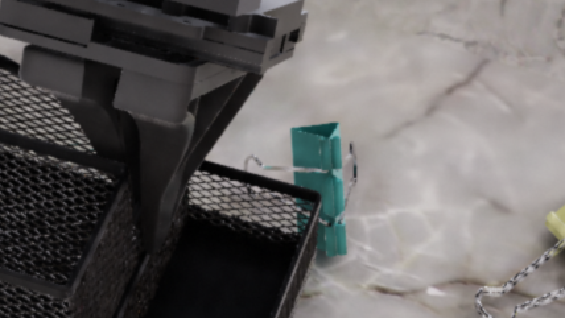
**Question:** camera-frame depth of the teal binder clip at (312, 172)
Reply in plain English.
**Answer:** Its depth is about 619 millimetres.

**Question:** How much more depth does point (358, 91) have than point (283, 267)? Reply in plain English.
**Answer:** Approximately 126 millimetres.

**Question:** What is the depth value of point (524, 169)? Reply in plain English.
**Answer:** It's 681 millimetres away.

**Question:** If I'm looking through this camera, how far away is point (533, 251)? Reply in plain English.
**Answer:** Close to 650 millimetres.

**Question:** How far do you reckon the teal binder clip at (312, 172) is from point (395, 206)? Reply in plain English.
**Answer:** Around 57 millimetres, point to point.

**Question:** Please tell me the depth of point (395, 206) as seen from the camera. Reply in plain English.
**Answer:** Approximately 660 millimetres.

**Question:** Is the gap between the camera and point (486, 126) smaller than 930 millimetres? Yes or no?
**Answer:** yes

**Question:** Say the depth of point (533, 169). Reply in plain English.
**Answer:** 681 millimetres from the camera.

